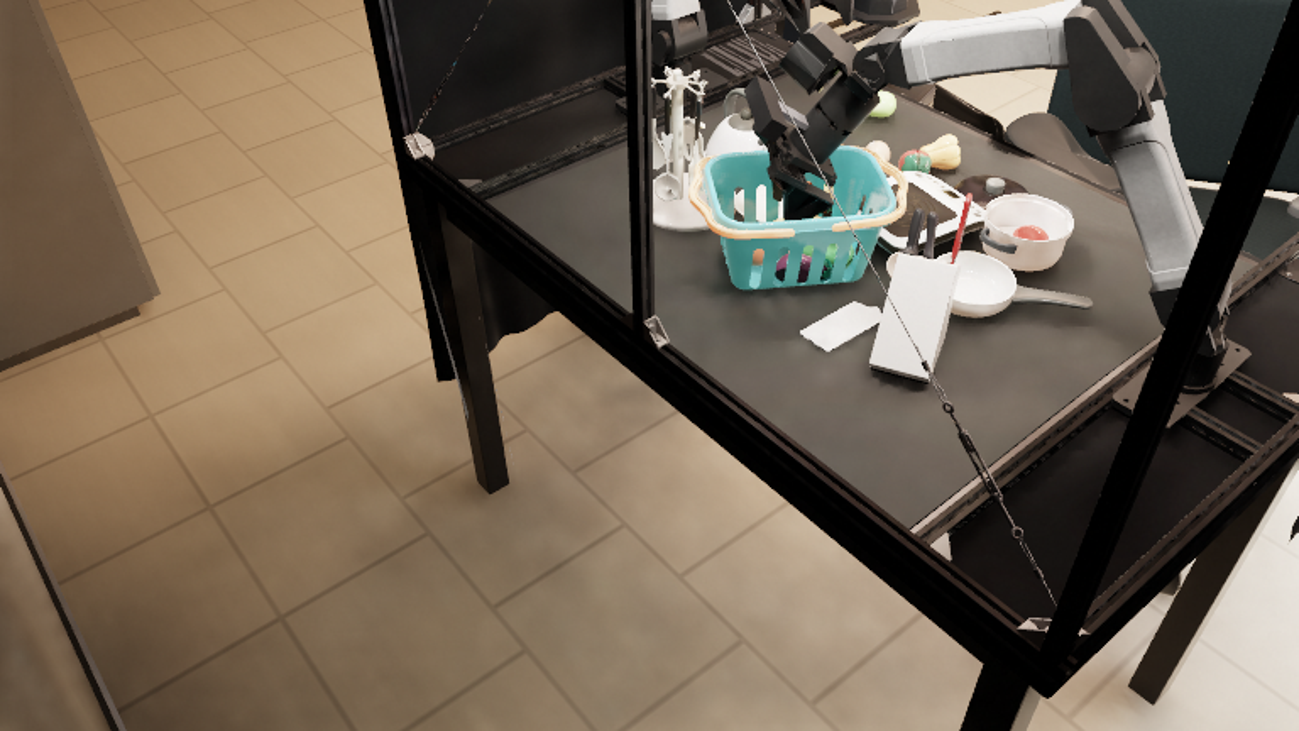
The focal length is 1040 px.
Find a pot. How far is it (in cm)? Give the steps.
Pixel: (1047, 212)
Edges: (984, 222), (1065, 242)
Span in pixels = sqrt((1065 - 984)^2 + (242 - 222)^2) = 83 px
Actual span ≈ 10.6 cm
Depth = focal length * actual span / span in pixels = 1040 * 10.6 / 83 = 132.8 cm
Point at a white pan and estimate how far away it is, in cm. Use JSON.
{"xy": [990, 274], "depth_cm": 138.4}
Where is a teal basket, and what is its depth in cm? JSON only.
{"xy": [739, 242], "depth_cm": 130.7}
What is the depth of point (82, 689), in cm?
156.3
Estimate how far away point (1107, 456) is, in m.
1.154
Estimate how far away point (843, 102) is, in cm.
123.2
